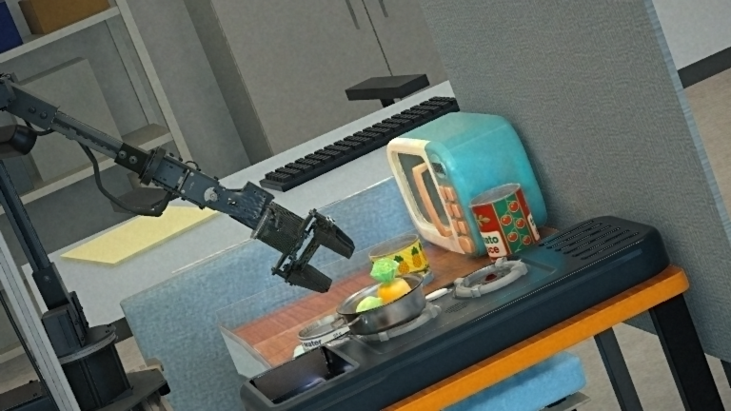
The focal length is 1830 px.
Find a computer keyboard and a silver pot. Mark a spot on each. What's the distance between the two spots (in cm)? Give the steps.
Computer keyboard: at (391, 127), depth ≈ 306.2 cm
Silver pot: at (370, 326), depth ≈ 192.8 cm
Offset across the image ≈ 26.1 cm
Depth offset = 306.2 − 192.8 = 113.4 cm
Straight-line distance = √(offset across the image² + depth offset²) = √(26.1² + 113.4²) = 116.4 cm
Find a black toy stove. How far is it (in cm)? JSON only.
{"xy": [395, 370], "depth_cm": 185.5}
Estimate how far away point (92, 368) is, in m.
2.06
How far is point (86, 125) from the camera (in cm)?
206.0
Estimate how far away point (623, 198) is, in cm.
203.5
